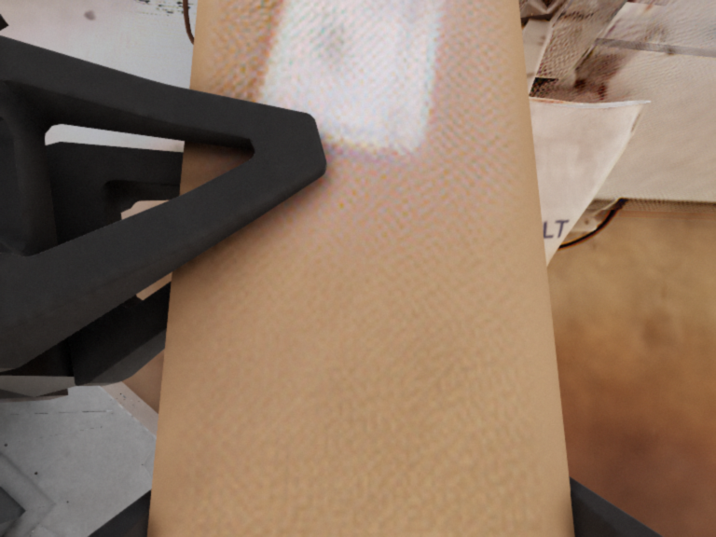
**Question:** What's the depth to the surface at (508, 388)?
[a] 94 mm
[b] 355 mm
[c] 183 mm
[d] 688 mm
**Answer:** [a]

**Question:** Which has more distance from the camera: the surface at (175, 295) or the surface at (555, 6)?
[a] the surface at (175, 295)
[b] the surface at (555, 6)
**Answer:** [b]

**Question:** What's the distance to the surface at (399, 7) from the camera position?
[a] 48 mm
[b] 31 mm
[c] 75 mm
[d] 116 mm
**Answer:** [d]

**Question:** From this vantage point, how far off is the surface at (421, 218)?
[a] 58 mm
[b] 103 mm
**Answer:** [b]

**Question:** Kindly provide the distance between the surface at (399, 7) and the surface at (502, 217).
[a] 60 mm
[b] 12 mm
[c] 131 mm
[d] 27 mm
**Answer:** [a]

